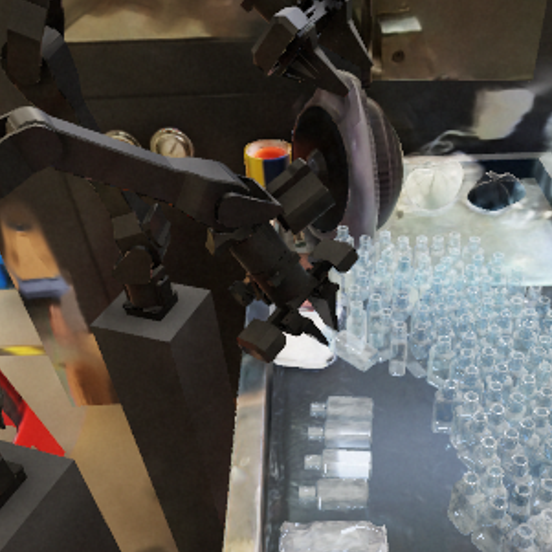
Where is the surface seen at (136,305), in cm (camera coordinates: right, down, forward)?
(-21.3, 5.4, 102.0)

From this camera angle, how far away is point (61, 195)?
142.5 cm

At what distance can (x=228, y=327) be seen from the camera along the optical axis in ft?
5.27

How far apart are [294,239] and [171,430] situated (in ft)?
1.34

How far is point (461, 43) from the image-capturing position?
96.8cm

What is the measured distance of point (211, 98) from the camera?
4.255 feet

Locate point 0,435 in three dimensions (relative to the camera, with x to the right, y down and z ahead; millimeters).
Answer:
(-773, 465, 1827)

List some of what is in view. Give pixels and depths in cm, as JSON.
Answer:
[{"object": "clear bottle", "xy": [338, 345], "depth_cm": 81.0}, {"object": "silvery plastic packet", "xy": [351, 536], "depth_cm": 62.4}]

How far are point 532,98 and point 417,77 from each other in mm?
387

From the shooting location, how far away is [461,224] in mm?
1181

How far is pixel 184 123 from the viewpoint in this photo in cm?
132.7

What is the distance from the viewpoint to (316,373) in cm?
88.3

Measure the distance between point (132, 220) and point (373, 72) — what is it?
425 millimetres

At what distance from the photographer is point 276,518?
26.98 inches
